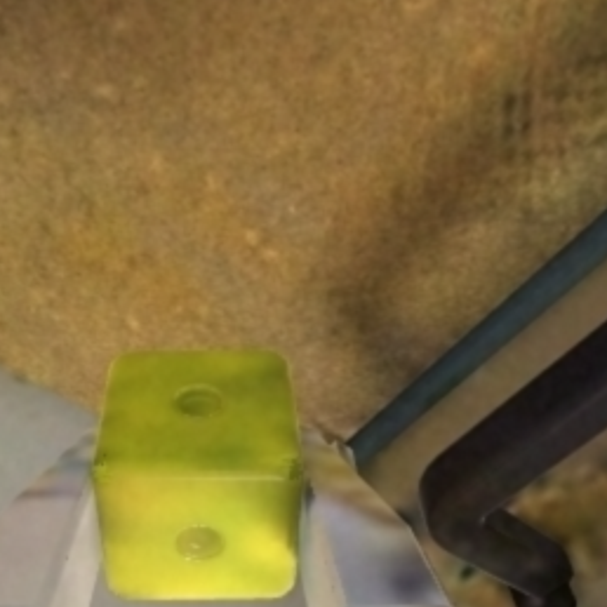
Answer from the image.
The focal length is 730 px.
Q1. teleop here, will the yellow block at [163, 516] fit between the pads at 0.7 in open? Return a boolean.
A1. False

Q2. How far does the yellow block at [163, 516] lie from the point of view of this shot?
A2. Looks like 12.4 cm.

